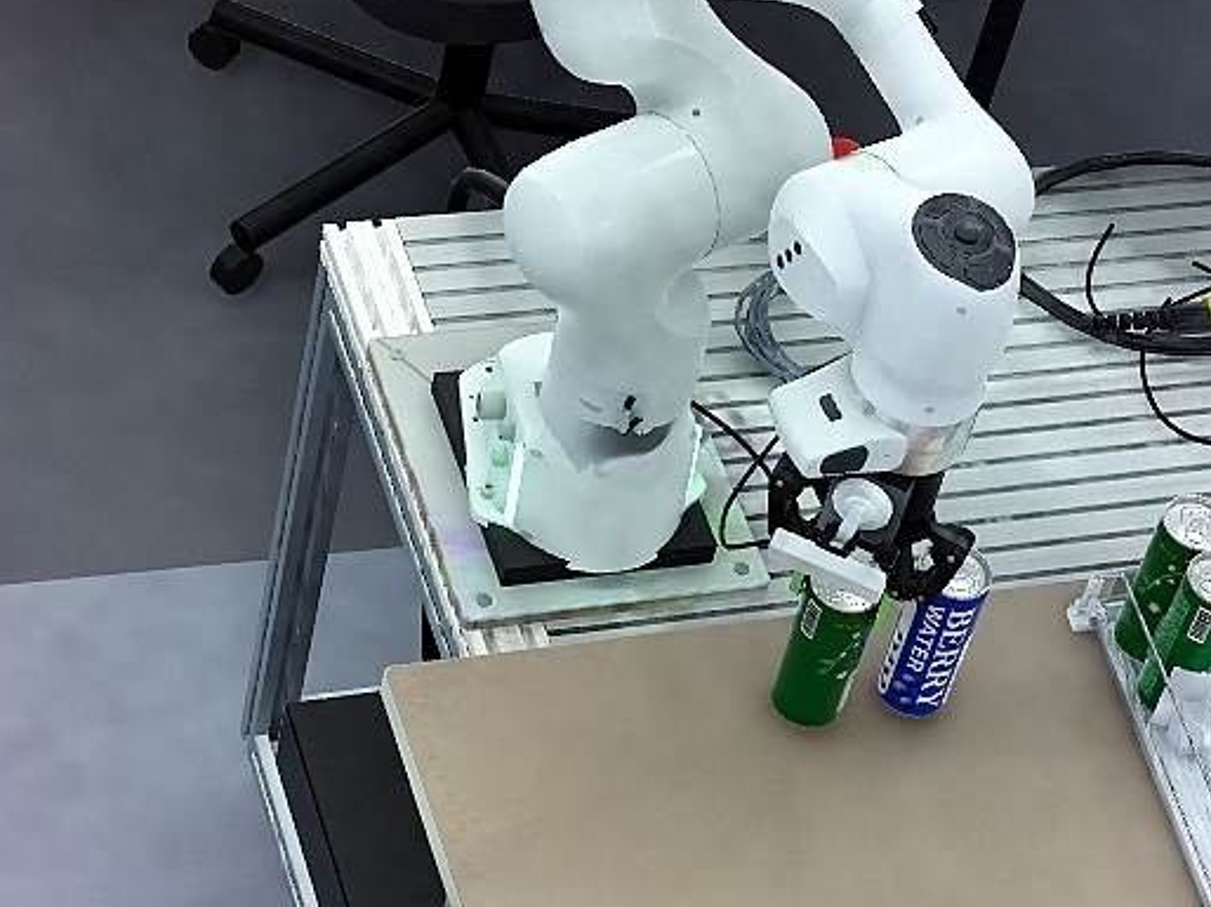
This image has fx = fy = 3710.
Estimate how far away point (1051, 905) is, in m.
2.52
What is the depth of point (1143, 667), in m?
2.64
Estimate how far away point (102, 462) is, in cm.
382.7
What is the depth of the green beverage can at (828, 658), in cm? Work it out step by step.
Actual size ≈ 5.2 cm
Opposite edges: (785, 644), (857, 668)
Size in the image = √((857 − 785)² + (668 − 644)²) = 76 px
Distance = focal length × actual size / size in the image = 3710 × 5.2 / 76 = 253.8 cm
